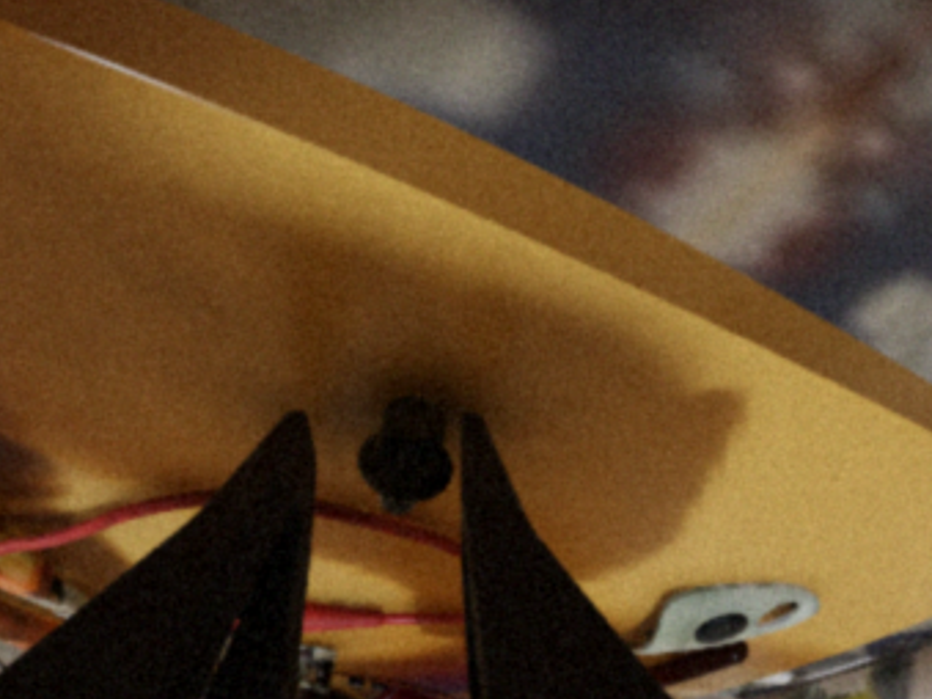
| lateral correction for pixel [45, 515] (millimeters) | left 104 |
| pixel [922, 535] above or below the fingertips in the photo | below |
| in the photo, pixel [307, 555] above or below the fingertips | below |
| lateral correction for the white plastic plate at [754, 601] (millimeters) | right 100 |
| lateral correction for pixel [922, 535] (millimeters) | right 144 |
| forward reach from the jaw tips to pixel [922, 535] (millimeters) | 13 |
